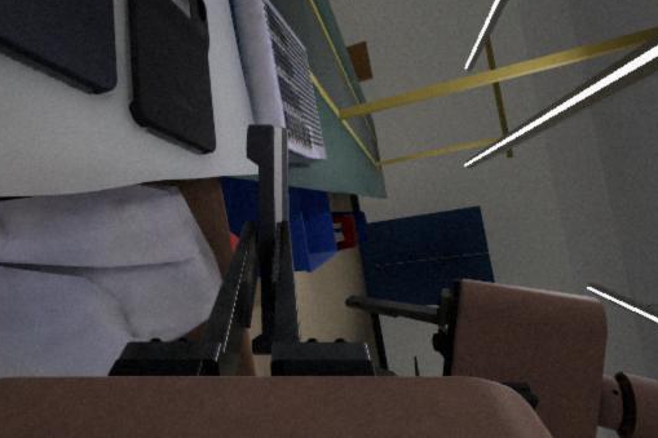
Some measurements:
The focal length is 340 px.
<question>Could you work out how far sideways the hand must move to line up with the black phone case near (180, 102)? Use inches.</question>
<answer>Left 3.9 inches.</answer>
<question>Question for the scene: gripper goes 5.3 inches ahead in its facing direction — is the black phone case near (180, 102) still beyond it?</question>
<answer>Yes.</answer>
